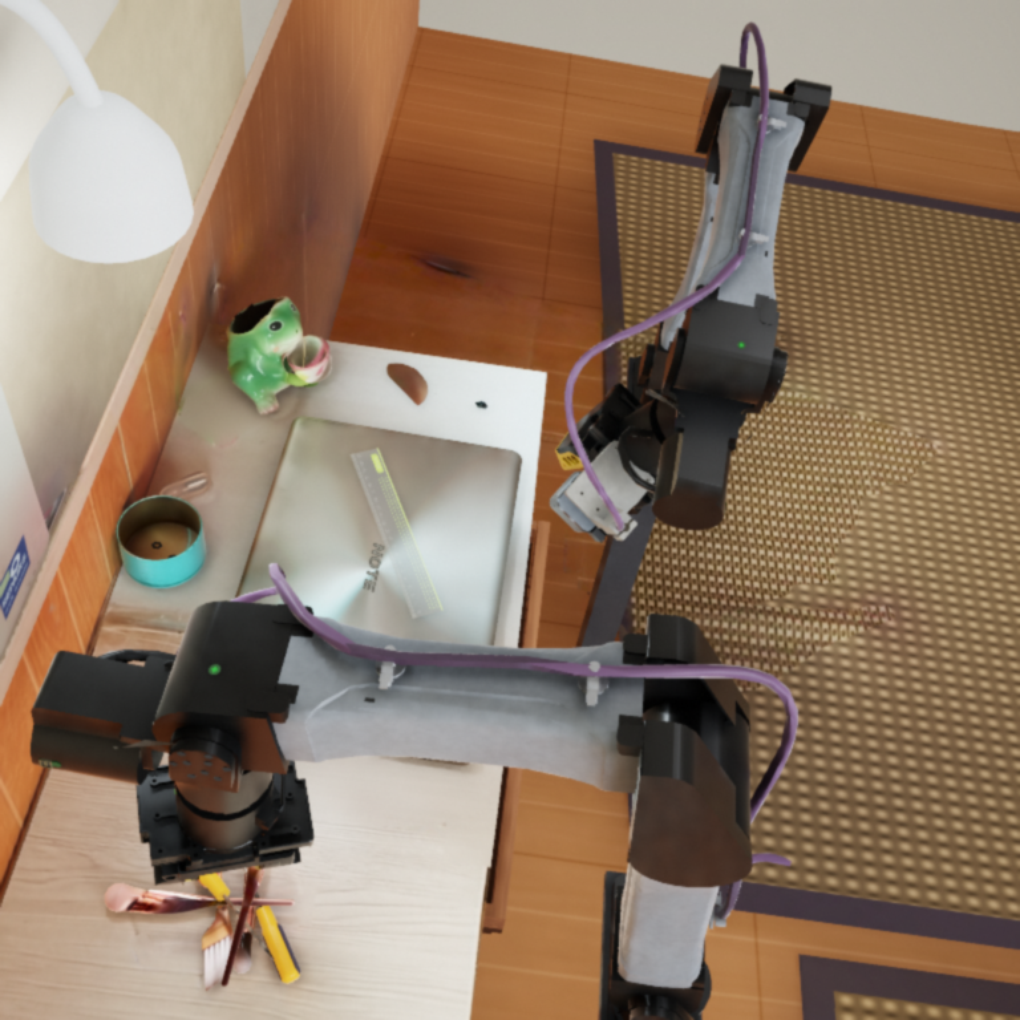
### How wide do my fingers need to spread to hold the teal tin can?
7.6 centimetres

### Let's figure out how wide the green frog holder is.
9.4 centimetres

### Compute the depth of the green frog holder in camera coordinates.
124.0 centimetres

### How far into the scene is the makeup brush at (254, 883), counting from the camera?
94.0 centimetres

